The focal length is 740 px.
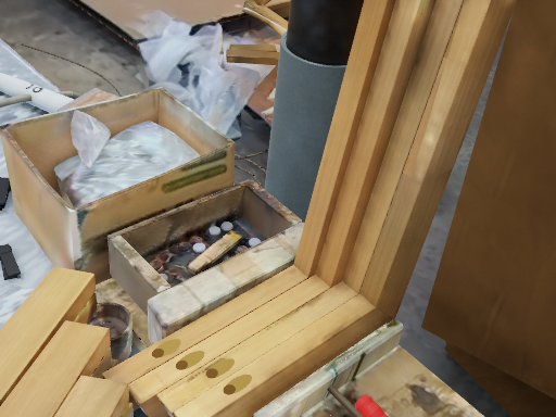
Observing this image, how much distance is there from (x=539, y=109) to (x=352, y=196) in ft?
2.111

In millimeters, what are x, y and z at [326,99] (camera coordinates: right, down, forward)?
(90, -204, 1386)

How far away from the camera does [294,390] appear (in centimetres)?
77.1

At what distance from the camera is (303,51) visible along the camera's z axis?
1353 millimetres

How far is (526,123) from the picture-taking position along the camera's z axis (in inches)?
52.02

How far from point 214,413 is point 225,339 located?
3.60 inches

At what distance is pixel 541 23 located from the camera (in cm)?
123.0

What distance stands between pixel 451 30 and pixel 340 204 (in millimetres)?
228

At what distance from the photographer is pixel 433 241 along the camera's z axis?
88.82 inches

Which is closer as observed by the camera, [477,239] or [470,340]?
[477,239]

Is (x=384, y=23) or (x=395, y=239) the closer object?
(x=384, y=23)

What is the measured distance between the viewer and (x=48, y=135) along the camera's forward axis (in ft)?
3.285

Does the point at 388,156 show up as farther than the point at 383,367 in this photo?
No

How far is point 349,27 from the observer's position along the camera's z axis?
51.57 inches

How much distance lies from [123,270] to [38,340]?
174 millimetres

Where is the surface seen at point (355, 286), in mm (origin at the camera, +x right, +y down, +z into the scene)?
(89, 89, 852)

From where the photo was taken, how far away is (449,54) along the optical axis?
67.5 cm

